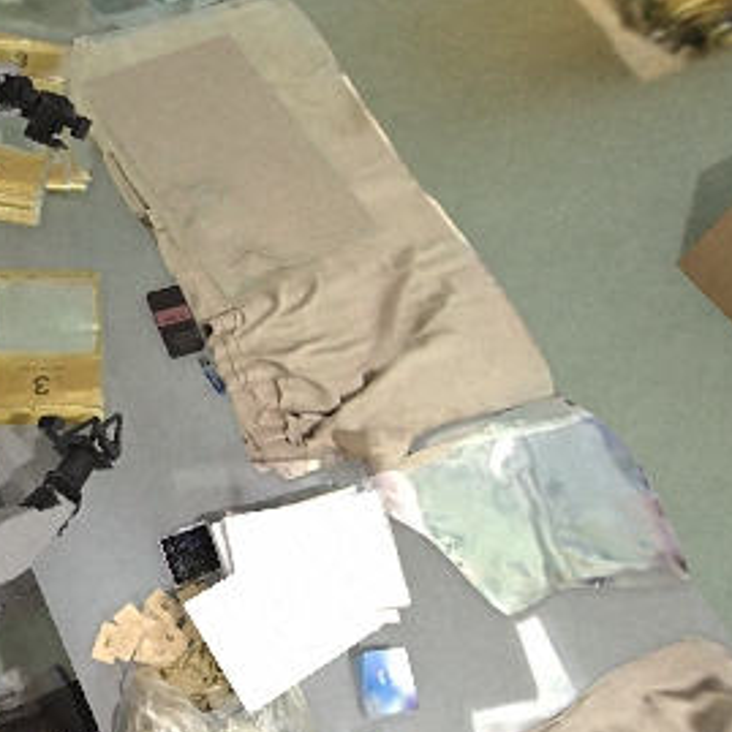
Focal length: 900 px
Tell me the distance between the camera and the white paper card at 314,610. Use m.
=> 1.55
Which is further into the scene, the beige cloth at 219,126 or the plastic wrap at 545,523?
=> beige cloth
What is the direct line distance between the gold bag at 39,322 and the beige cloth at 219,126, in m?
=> 0.68
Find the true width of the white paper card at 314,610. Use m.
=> 0.28
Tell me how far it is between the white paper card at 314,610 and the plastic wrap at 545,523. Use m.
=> 0.57
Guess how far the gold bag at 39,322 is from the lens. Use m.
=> 1.86
